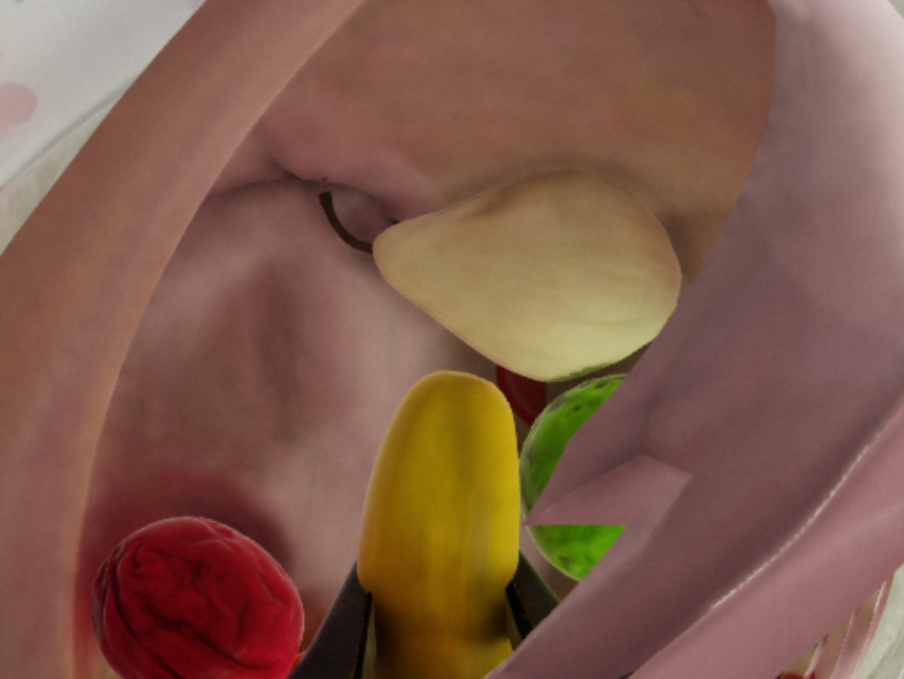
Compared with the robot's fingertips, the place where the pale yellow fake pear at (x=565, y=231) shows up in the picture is higher.
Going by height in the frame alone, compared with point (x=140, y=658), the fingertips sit higher.
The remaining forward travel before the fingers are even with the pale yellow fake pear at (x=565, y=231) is 5.2cm.
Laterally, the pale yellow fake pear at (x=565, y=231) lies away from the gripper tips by 3.5cm to the right.
